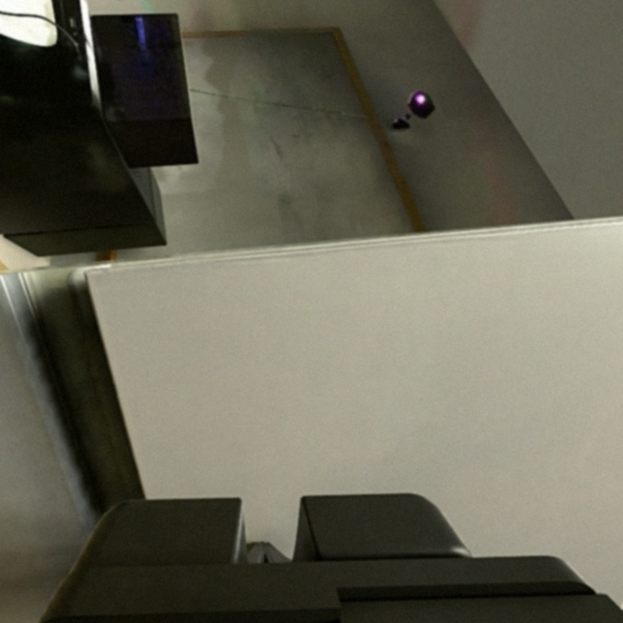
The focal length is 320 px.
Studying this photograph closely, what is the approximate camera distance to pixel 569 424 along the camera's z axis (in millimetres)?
158

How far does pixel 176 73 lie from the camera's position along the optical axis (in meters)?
0.589

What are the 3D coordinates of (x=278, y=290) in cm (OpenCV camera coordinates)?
(-1.3, -0.6, 10.8)

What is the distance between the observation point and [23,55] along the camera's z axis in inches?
19.36

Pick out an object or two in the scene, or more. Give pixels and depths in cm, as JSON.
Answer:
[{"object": "black box", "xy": [152, 122], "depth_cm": 57.2}]

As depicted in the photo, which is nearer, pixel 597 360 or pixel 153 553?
pixel 153 553

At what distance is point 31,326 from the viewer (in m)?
0.111

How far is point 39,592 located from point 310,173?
1.525 metres

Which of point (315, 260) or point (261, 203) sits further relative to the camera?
point (261, 203)

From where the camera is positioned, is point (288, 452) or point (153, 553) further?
point (288, 452)

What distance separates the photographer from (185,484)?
4.33 inches

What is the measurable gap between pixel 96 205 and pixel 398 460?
889 mm

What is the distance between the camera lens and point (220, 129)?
152.3 centimetres

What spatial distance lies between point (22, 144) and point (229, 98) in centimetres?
130.3

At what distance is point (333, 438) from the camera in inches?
4.92

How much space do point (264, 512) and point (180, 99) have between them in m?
0.668

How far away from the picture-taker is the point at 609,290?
0.482 feet

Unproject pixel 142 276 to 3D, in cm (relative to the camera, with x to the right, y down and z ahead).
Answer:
(-5.3, -1.0, 9.5)
